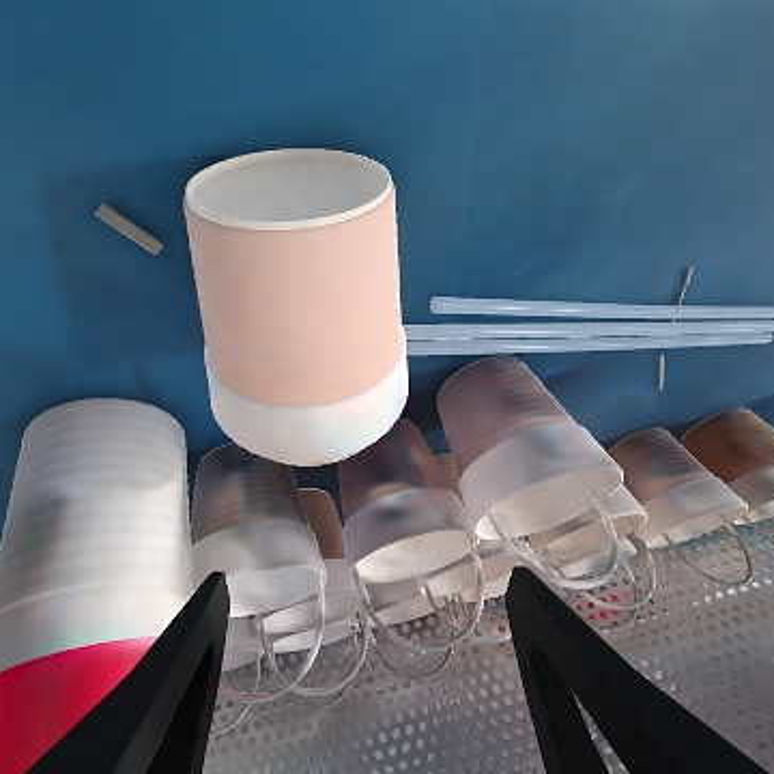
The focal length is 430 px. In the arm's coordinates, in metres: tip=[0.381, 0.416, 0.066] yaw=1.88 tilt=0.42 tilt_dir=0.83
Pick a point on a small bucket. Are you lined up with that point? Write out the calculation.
Small bucket: pixel (459, 572)
Going straight down, the gripper lands at: (333, 447)
Gap right in the image ≈ 0.091 m
Gap up in the image ≈ -0.214 m
Image right, in the arm's axes = (cos(yaw), sin(yaw)) = (cos(1.88), sin(1.88)) = (-0.304, 0.953)
Image up, in the arm's axes = (-sin(yaw), cos(yaw)) = (-0.953, -0.304)
Move = gap right · image right + gap up · image up = 0.091 · (-0.304, 0.953) + (-0.214) · (-0.953, -0.304) = (0.176, 0.152) m
New position = tip + move = (0.381, 0.416) + (0.176, 0.152) = (0.557, 0.568) m
Length of the move = √(0.176² + 0.152²) = 0.233 m
Lined up (within 0.02 m)? 0.233 ≥ 0.02, so no
